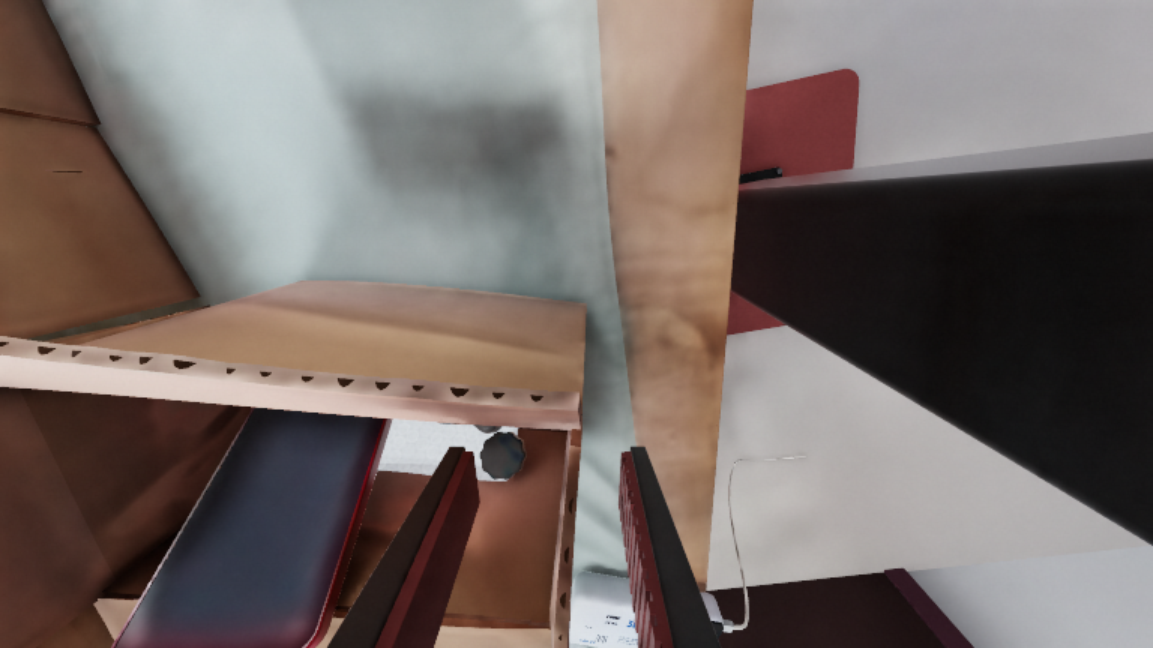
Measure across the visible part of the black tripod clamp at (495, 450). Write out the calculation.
Real span ≈ 2.9 cm
Endpoints: (479, 454), (523, 445)
Span in pixels = √((523 - 479)² + (454 - 445)²) = 45 px
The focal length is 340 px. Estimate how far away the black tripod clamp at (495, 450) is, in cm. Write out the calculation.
Distance = focal length × real span / span in pixels = 340 × 2.9 / 45 = 21.9 cm
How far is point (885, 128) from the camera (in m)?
0.661
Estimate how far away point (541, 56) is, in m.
0.197
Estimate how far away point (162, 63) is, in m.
0.200
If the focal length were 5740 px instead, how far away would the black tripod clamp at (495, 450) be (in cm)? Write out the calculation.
Distance = focal length × real span / span in pixels = 5740 × 2.9 / 45 = 369.9 cm
